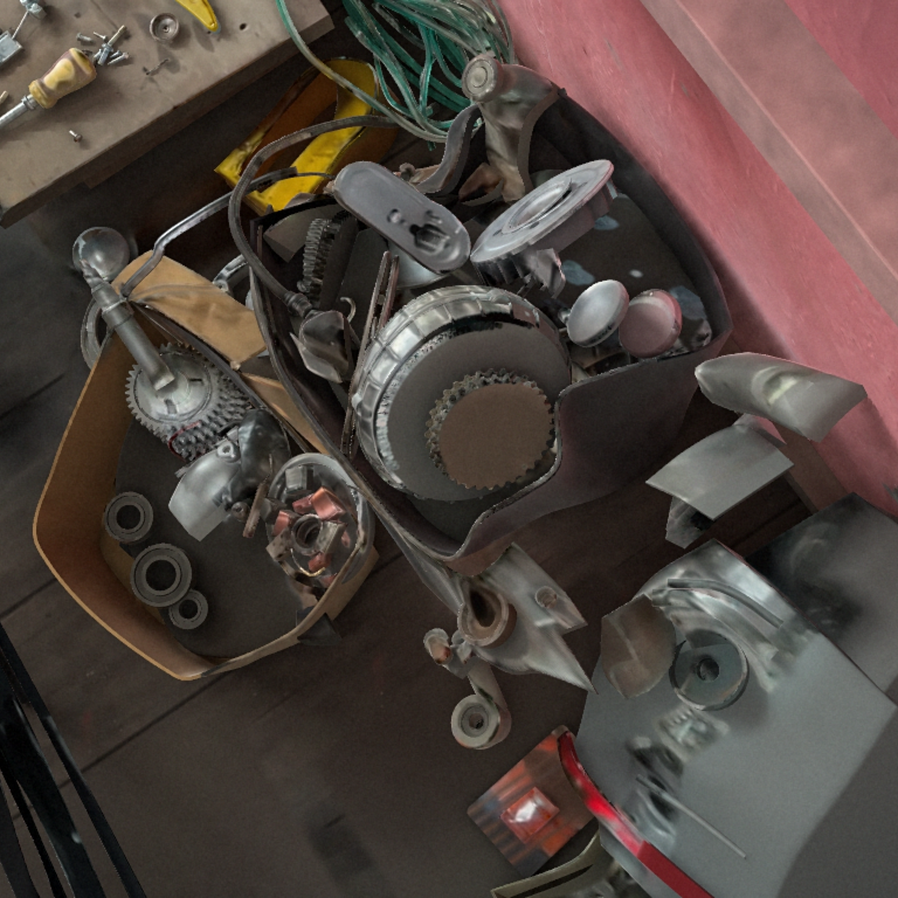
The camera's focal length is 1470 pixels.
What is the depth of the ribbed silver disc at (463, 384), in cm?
111.6
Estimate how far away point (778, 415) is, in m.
1.034
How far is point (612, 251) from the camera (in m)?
1.207
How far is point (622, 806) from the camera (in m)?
1.190
